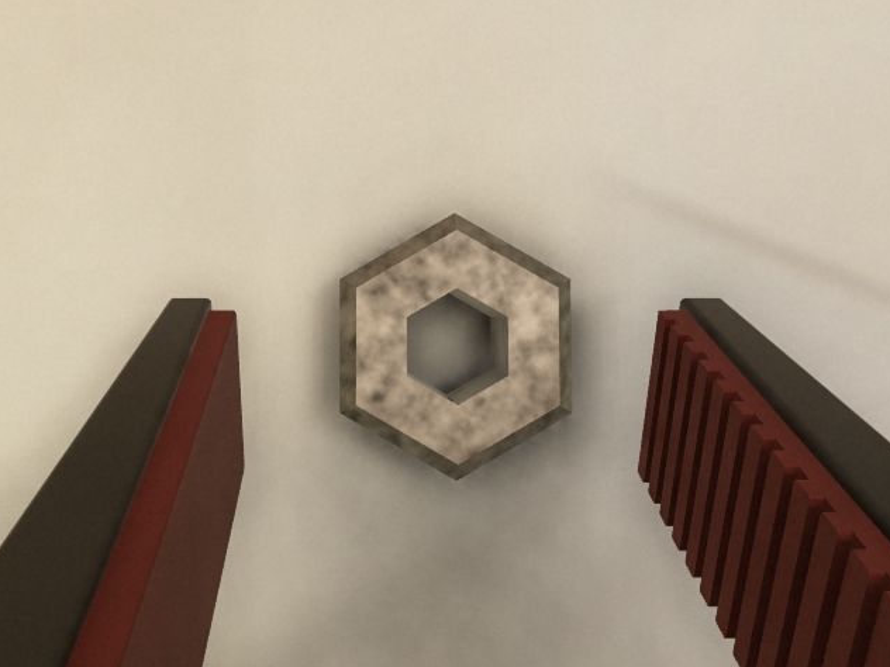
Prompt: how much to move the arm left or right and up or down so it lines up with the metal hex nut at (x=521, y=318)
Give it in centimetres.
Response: Right 1.1 cm, up 0.4 cm.

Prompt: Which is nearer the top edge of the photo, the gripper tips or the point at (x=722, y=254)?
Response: The point at (x=722, y=254).

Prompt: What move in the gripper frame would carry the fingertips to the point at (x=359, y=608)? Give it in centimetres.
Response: Left 1.0 cm, down 4.1 cm, forward 1.0 cm.

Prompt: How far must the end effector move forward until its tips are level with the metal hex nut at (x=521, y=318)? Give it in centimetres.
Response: 1.2 cm.

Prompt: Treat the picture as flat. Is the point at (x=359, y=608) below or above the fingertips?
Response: Below.

